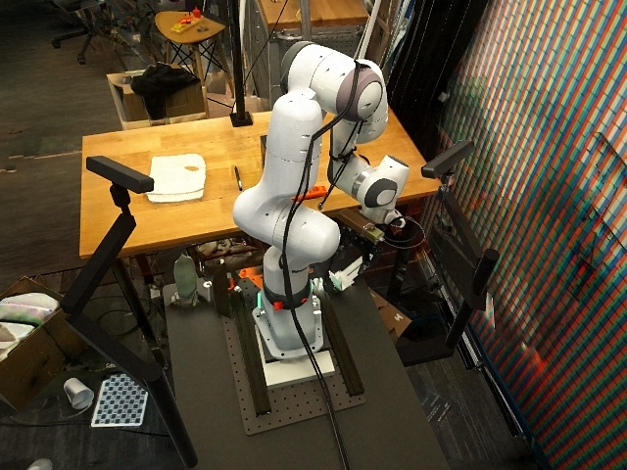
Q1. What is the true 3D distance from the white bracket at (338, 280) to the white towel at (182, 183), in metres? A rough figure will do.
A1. 0.6

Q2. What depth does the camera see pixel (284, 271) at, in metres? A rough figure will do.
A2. 1.1

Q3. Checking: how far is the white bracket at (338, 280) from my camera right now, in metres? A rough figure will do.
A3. 1.5

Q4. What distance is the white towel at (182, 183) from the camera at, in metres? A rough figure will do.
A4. 1.7

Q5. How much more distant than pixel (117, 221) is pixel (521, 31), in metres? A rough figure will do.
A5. 0.5

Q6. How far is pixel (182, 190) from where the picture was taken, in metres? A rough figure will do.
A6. 1.7

